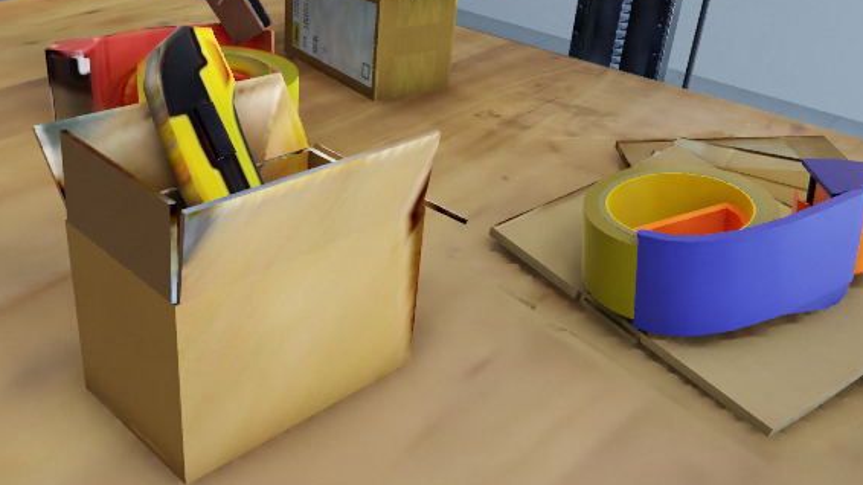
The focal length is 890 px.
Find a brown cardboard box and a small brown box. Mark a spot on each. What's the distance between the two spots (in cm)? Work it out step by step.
Brown cardboard box: at (365, 26), depth ≈ 72.9 cm
Small brown box: at (313, 328), depth ≈ 37.6 cm
Difference across the image ≈ 21.4 cm
Depth difference = 72.9 − 37.6 = 35.3 cm
Distance = √(difference across the image² + depth difference²) = √(21.4² + 35.3²) = 41.3 cm
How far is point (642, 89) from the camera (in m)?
0.842
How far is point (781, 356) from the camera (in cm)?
45.6
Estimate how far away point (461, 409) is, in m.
0.414
